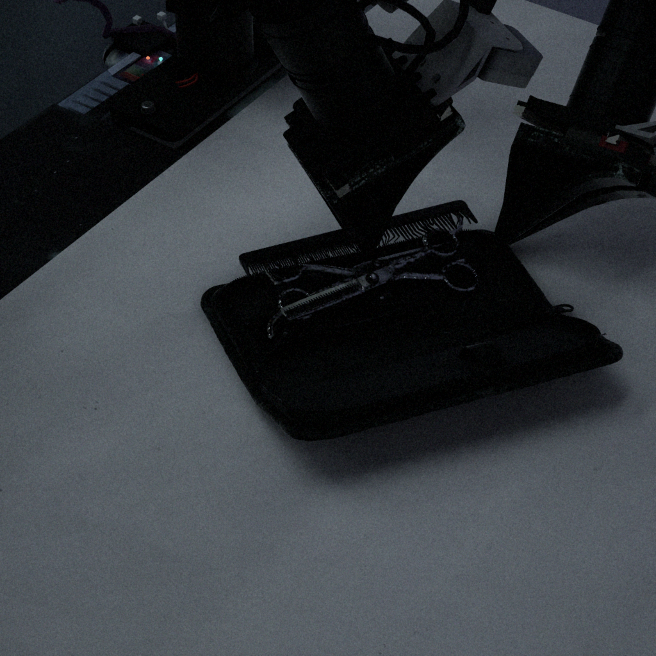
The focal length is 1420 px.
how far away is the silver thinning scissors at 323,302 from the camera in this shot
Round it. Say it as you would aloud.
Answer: Ninety-five centimetres.
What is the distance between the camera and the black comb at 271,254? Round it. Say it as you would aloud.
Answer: Ninety-five centimetres.
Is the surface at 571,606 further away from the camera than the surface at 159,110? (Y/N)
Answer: N.
